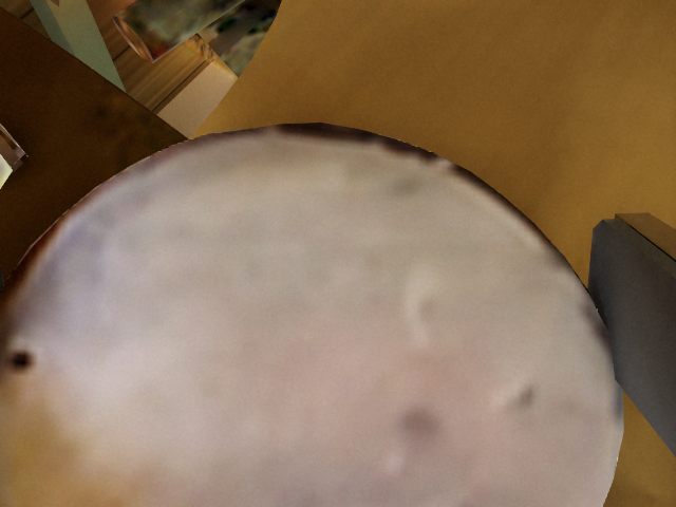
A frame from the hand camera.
**Question:** Which is the more distant of pixel (487, 458) and pixel (529, 89)?
**Answer:** Probably pixel (529, 89).

**Question:** Would you say pixel (109, 189) sits under 7 inches away from the camera? Yes or no?
**Answer:** Yes

**Question:** the depth at pixel (520, 392)?
**Answer:** 2.9 inches.

**Question:** Compute the norm of the vector from pixel (109, 189) to pixel (649, 18).
**Answer:** The distance is about 5.0 inches.

